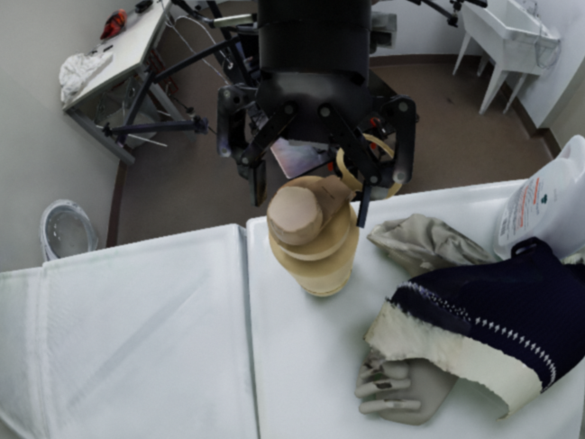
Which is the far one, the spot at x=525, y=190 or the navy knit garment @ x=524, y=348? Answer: spot at x=525, y=190
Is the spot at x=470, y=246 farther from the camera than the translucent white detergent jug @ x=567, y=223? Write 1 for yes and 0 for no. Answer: 1
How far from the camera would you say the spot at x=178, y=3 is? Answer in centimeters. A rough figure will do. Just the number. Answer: 18
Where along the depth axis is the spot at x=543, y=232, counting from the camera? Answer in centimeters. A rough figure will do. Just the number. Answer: 25
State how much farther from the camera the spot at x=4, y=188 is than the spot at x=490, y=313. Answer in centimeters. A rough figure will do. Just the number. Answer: 65
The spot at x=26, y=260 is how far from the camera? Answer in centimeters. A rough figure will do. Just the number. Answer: 100
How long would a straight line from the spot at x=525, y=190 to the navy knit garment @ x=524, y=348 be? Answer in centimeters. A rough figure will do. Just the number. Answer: 25
